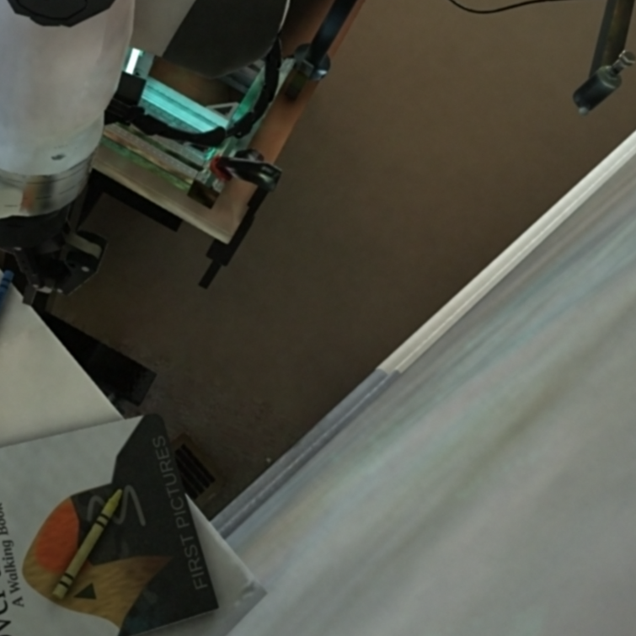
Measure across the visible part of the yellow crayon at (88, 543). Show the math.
True span ≈ 9.2 cm
Edge pixels: (56, 597), (120, 490)
Apparent span = √((120 - 56)² + (597 - 490)²) = 125 px
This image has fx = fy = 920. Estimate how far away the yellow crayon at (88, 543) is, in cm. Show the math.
Distance = focal length × true span / apparent span = 920 × 9.2 / 125 = 67.7 cm
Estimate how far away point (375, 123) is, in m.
2.458
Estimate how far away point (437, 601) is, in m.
0.362
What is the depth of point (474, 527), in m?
0.415
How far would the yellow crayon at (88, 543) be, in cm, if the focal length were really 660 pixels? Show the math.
Distance = focal length × true span / apparent span = 660 × 9.2 / 125 = 48.6 cm
